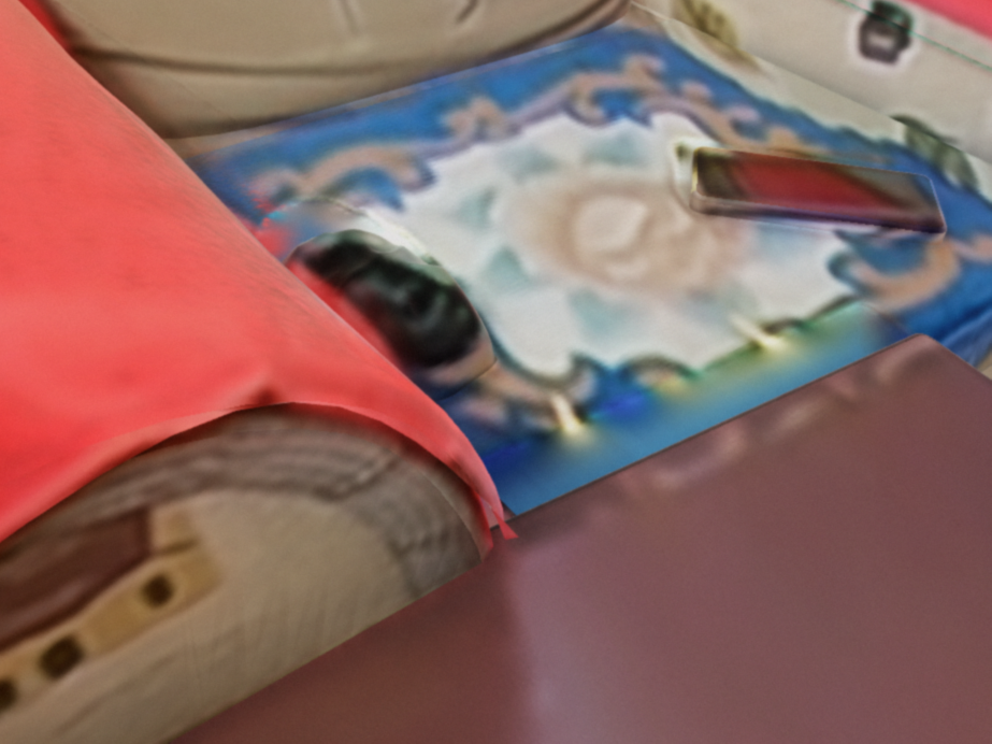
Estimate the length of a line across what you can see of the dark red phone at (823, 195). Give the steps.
Actual size: about 16.6 cm
Edges: (690, 177), (942, 212)
Apparent size = sqrt((942 - 690)^2 + (212 - 177)^2) = 254 px
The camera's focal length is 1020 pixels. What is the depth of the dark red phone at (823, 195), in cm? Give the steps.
Distance = focal length * actual size / apparent size = 1020 * 16.6 / 254 = 66.7 cm
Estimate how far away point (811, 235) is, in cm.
67.4
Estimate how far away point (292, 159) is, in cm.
72.9
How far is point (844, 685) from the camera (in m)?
0.383
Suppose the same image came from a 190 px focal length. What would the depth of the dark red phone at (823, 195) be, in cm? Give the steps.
Distance = focal length * actual size / apparent size = 190 * 16.6 / 254 = 12.4 cm
